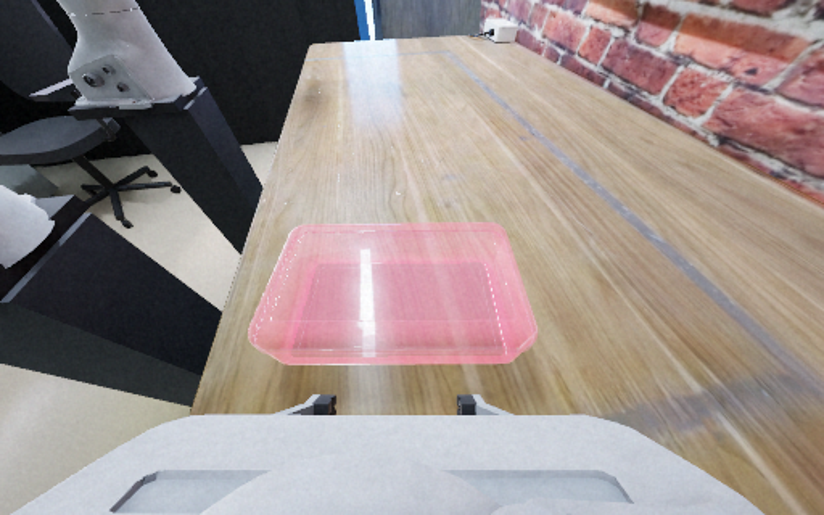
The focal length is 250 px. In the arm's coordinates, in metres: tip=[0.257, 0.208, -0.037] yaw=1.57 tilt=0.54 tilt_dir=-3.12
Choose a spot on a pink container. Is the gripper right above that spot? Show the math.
Pink container: pixel (362, 309)
Where the gripper would land: (399, 413)
Error right in the image ≈ -0.025 m
Error up in the image ≈ 0.056 m
Image right, in the arm's axes = (cos(yaw), sin(yaw)) = (cos(1.57), sin(1.57)) = (0.001, 1.000)
Image up, in the arm's axes = (-sin(yaw), cos(yaw)) = (-1.000, 0.001)
Move = error right * image right + error up * image up = -0.025 * (0.001, 1.000) + 0.056 * (-1.000, 0.001) = (-0.056, -0.025) m
Target = tip + move = (0.257, 0.208) + (-0.056, -0.025) = (0.201, 0.183) m
Length of the move = sqrt((-0.056)^2 + (-0.025)^2) = 0.061 m
Lined up (within 0.02 m)? 0.061 >= 0.02, so no
